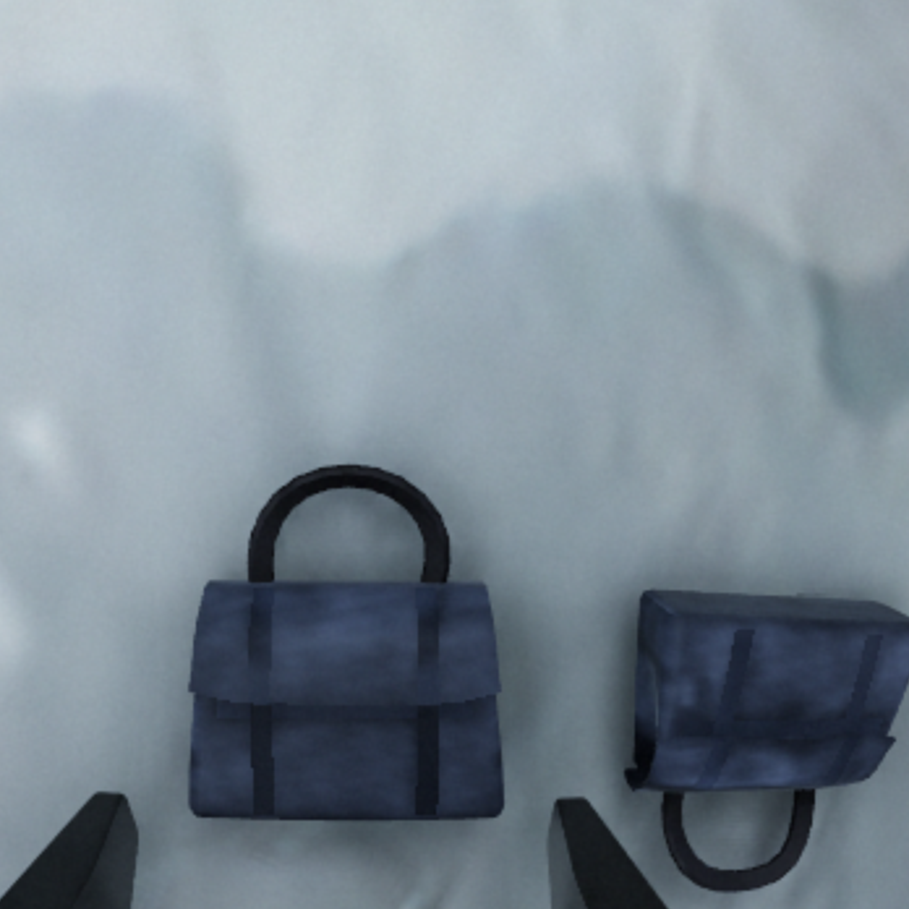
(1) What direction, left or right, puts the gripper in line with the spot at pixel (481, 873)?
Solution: right
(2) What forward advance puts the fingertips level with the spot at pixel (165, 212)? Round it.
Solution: 2in
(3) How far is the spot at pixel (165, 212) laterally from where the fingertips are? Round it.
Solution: 1in to the left
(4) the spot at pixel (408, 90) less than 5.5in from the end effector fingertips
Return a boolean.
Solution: true
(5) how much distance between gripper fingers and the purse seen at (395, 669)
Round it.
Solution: 1in
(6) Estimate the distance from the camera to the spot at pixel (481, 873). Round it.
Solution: 5in
